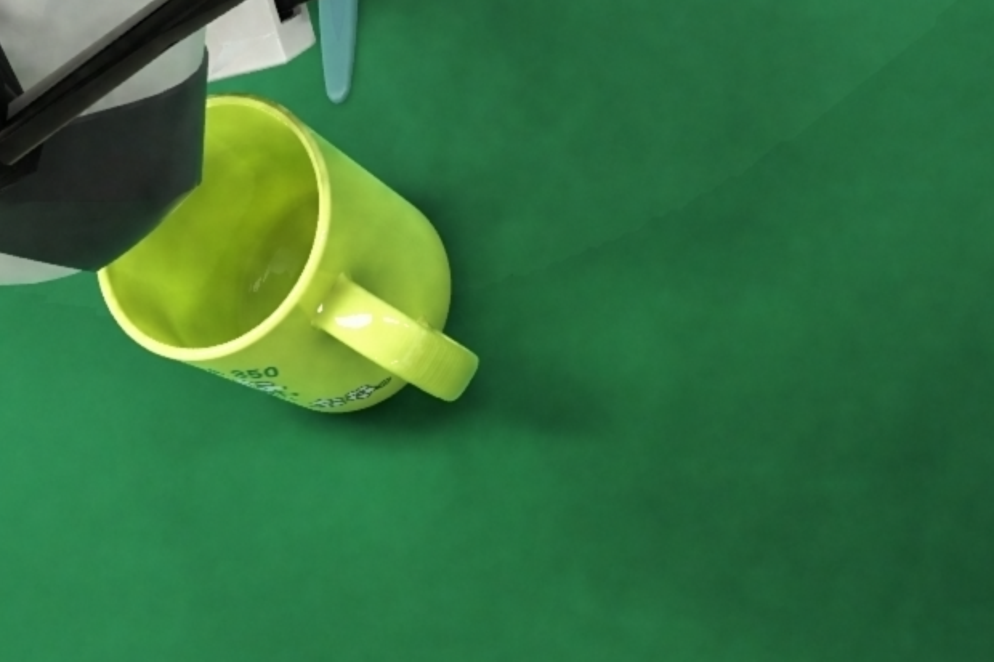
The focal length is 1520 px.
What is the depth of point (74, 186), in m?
0.261
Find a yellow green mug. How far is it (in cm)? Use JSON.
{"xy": [274, 287], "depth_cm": 56.2}
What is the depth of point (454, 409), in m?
0.525
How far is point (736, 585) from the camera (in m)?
0.474
